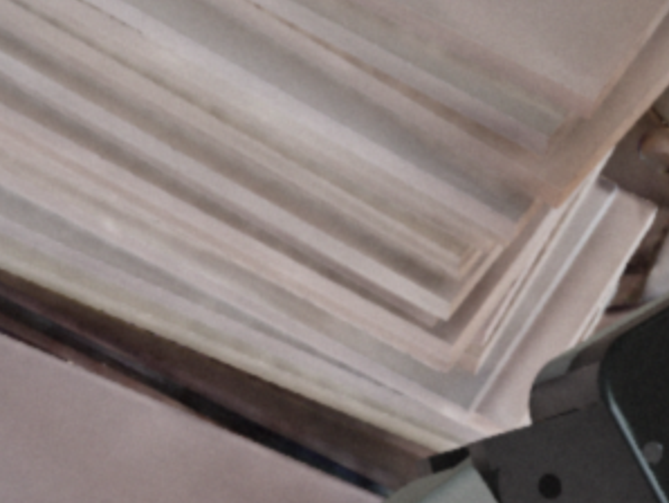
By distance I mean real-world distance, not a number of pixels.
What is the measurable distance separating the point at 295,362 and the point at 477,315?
4.08 inches

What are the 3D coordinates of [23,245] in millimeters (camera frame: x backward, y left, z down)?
(-928, 115, -2)

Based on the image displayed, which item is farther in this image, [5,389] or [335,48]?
[5,389]

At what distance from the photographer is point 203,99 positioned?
0.816 m

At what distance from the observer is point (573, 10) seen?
2.553 feet

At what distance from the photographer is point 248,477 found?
0.870m

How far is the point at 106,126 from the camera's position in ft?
2.757

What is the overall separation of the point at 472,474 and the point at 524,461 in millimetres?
13

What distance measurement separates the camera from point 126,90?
836 mm

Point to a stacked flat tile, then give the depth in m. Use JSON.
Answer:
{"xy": [203, 113], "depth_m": 0.814}

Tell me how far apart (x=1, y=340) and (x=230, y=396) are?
0.095 metres

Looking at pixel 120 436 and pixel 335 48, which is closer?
pixel 335 48

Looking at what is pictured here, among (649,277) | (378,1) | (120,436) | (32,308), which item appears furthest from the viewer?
(649,277)

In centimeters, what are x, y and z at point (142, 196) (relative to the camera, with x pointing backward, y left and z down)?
(-84.9, 6.5, -1.9)

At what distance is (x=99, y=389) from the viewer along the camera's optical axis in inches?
34.90

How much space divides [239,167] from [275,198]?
0.017 m

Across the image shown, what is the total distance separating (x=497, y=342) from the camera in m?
0.887

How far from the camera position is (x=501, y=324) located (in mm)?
881
